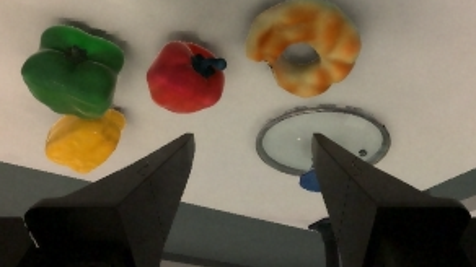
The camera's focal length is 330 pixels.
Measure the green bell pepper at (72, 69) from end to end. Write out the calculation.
Real span ≈ 7.7 cm
Endpoints: (56, 112), (87, 33)
Span in pixels = sqrt((87 - 56)^2 + (112 - 33)^2) = 85 px
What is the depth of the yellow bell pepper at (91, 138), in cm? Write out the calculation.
Real span ≈ 8.0 cm
Endpoints: (54, 123), (115, 149)
Span in pixels = sqrt((115 - 54)^2 + (149 - 123)^2) = 66 px
Distance from the camera = focal length * real span / span in pixels = 330 * 8.0 / 66 = 40.0 cm
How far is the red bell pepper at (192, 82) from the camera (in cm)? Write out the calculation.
Real span ≈ 6.6 cm
Endpoints: (151, 62), (221, 97)
Span in pixels = sqrt((221 - 151)^2 + (97 - 62)^2) = 78 px
Distance from the camera = focal length * real span / span in pixels = 330 * 6.6 / 78 = 27.9 cm
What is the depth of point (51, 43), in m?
0.273
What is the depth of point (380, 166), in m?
0.477
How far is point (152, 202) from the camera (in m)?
0.119
